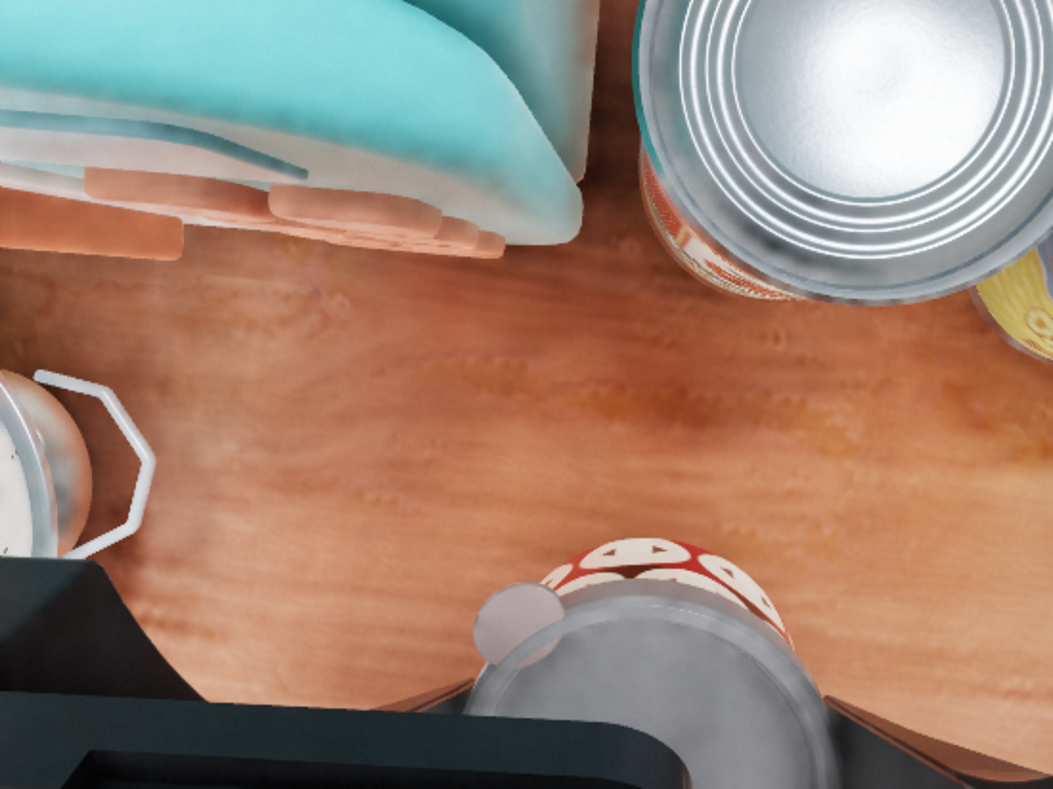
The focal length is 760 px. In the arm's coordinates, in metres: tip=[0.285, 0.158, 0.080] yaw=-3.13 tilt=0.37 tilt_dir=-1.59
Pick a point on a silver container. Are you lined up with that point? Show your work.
Silver container: pixel (58, 458)
Going straight down, the gripper lands at: (642, 676)
Gap right in the image ≈ -0.151 m
Gap up in the image ≈ 0.036 m
Image right, in the arm's axes = (cos(yaw), sin(yaw)) = (cos(-3.13), sin(-3.13)) = (-1.000, -0.012)
Image up, in the arm's axes = (-sin(yaw), cos(yaw)) = (0.012, -1.000)
Move = gap right × image right + gap up × image up = -0.151 × (-1.000, -0.012) + 0.036 × (0.012, -1.000) = (0.151, -0.034) m
Goal = tip + move = (0.285, 0.158) + (0.151, -0.034) = (0.436, 0.124) m
Distance to move = √(0.151² + (-0.034)²) = 0.155 m
Lined up (within 0.02 m)? 0.155 ≥ 0.02, so no
